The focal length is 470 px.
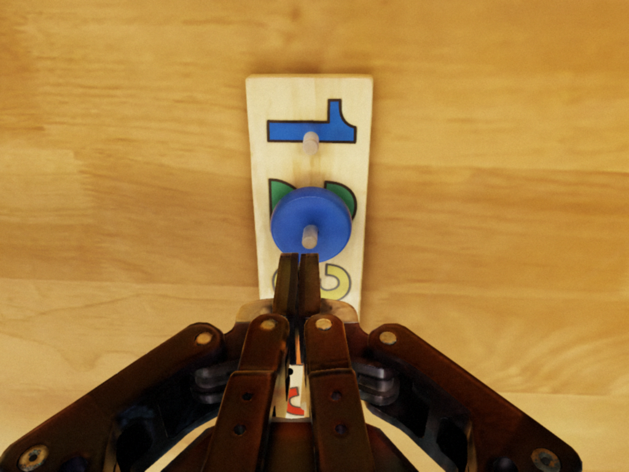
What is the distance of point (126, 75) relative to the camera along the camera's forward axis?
20.6cm

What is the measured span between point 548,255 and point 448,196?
6.8 cm

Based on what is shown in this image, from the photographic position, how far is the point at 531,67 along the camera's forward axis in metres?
0.203

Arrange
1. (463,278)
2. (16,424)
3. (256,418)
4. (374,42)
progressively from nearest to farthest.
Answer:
(256,418) → (374,42) → (463,278) → (16,424)

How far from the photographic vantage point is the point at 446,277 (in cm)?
25.8

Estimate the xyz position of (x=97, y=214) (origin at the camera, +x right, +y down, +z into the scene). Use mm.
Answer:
(-111, -11, 240)

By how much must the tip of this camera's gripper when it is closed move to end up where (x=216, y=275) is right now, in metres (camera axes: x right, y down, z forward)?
(-0.049, 0.007, 0.075)

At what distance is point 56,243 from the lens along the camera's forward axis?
24.9cm

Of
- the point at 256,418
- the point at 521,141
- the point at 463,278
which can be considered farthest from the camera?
the point at 463,278

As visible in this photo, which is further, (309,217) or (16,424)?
(16,424)

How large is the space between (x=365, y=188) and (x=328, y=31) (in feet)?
0.229

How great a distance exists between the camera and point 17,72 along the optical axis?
205 mm

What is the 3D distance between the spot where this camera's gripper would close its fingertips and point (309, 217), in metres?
0.039

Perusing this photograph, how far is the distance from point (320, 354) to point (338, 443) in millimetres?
30

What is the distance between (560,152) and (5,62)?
0.832 ft

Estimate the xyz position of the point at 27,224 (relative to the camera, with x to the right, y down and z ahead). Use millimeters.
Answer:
(-149, -6, 243)

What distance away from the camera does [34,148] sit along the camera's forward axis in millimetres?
223

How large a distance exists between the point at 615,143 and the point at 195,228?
8.20 inches

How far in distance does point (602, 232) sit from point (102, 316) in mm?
280

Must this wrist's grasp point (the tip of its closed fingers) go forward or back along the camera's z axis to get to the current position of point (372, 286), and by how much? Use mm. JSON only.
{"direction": "forward", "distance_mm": 78}

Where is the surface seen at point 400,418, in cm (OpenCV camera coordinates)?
(2.5, 5.4, 13.8)

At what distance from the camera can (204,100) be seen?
0.211m

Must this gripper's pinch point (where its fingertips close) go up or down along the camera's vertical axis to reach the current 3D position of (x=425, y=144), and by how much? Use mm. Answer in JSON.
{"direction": "up", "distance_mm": 58}

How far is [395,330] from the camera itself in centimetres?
13.7

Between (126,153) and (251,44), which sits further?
(126,153)

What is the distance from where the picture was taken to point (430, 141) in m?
0.220

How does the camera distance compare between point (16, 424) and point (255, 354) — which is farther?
point (16, 424)
